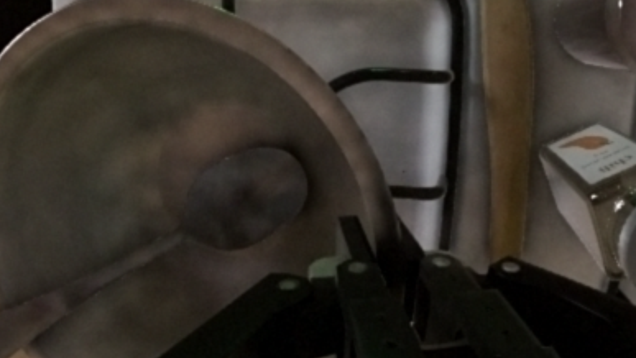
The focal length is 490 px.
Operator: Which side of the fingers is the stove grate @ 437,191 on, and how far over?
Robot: 50 mm to the right to line up with the stove grate @ 437,191.
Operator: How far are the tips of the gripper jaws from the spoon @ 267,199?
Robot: Roughly 72 mm.
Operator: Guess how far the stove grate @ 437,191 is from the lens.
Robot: Roughly 230 mm from the viewpoint.
